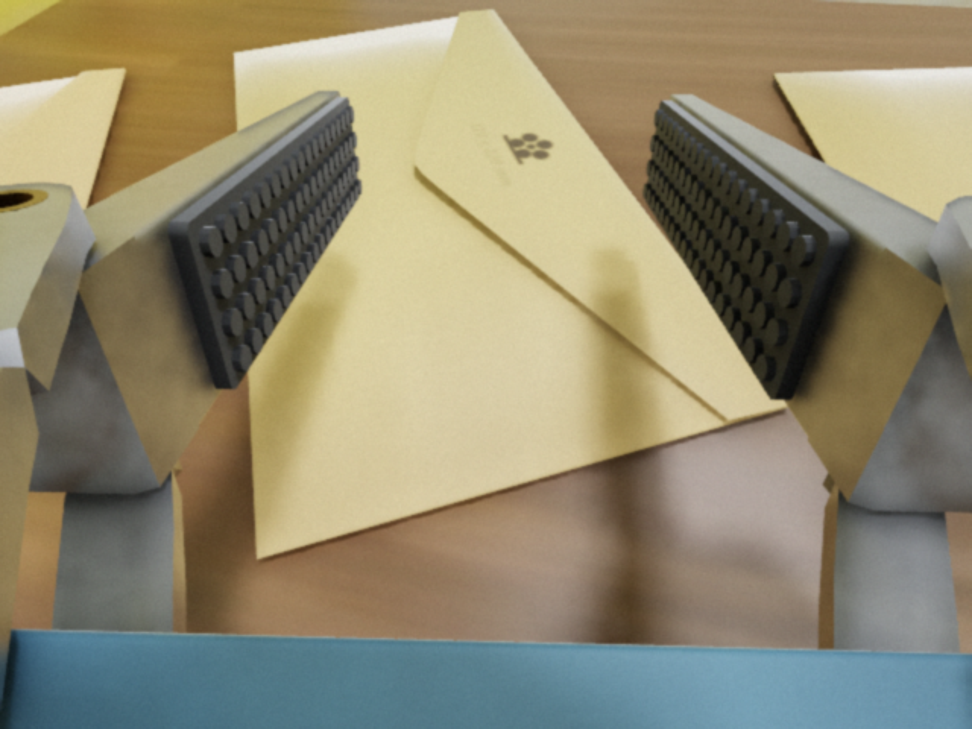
- How much approach distance remains between the fingertips and pixel (564, 160), in cm?
- ~4.9 centimetres.
- For the fingertips, which is closer: pixel (539, 104) or pixel (899, 73)?
- Pixel (539, 104).
- If you want to line up with pixel (564, 160), is it a left or a right move?
- Right.
